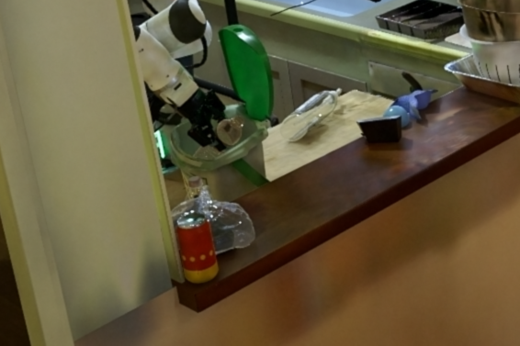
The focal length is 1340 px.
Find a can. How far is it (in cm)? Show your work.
Pixel: (196, 240)
Edge pixels: (190, 213), (203, 282)
Apparent size = √((203 - 190)² + (282 - 213)²) = 70 px
Actual size ≈ 13.4 cm
Distance from the camera = focal length · actual size / apparent size = 1340 · 13.4 / 70 = 256.5 cm
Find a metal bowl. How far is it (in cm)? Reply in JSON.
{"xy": [503, 25], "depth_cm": 319.2}
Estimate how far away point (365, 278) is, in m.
2.973
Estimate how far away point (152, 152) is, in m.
2.512
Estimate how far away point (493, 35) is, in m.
3.211
